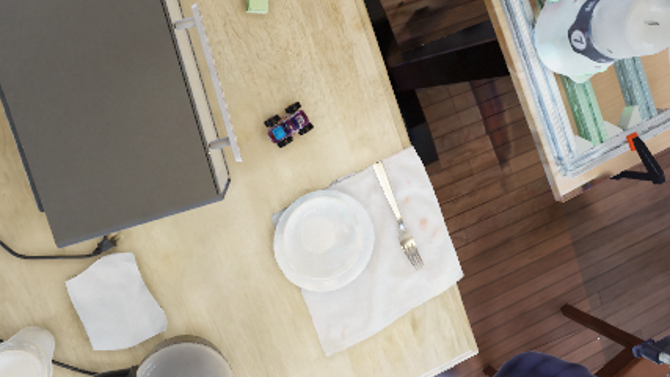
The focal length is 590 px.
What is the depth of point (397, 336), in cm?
107.2
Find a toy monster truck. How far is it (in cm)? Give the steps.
Location: (286, 124)
Edges: (268, 137), (305, 114)
Span in pixels = √((305 − 268)² + (137 − 114)²) = 44 px
True span ≈ 7.0 cm
Distance from the camera = focal length × true span / span in pixels = 590 × 7.0 / 44 = 93.9 cm
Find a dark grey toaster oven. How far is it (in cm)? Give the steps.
Location: (79, 55)
Edges: (1, 100), (208, 39)
Span in pixels = √((208 − 1)² + (100 − 39)²) = 216 px
True span ≈ 24.4 cm
Distance from the camera = focal length × true span / span in pixels = 590 × 24.4 / 216 = 66.6 cm
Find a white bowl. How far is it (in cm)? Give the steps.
Location: (330, 223)
Edges: (323, 196), (323, 279)
Span in pixels = 279 − 196 = 83 px
True span ≈ 13.7 cm
Distance from the camera = focal length × true span / span in pixels = 590 × 13.7 / 83 = 97.4 cm
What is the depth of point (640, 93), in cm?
119.5
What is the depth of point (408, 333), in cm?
107.8
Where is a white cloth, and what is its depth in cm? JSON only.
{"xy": [410, 186], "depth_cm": 105.2}
